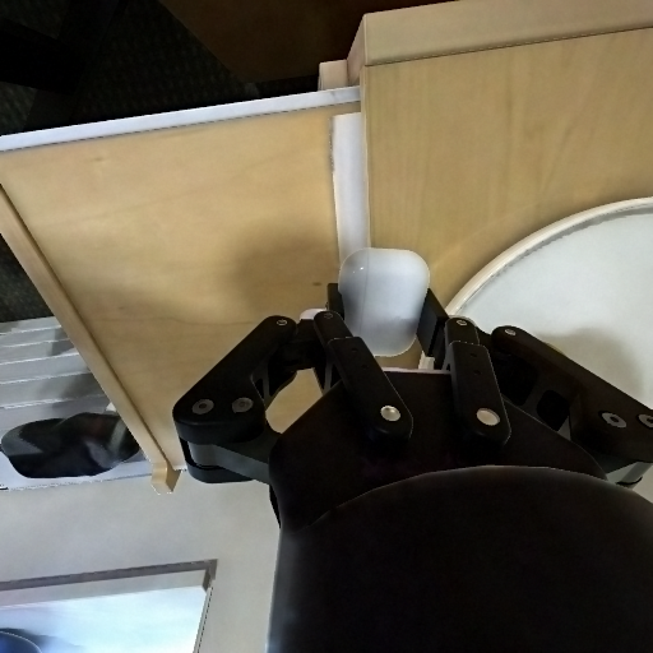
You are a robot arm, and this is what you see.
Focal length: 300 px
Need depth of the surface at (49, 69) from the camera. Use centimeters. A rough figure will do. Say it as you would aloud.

Fifty-eight centimetres.

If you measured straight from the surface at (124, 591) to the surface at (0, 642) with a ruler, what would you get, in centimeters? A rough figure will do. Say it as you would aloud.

Eighteen centimetres.

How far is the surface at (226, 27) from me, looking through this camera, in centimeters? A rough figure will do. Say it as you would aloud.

Thirty-seven centimetres.

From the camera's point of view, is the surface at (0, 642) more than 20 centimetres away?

Yes.

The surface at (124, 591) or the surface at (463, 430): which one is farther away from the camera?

The surface at (124, 591).

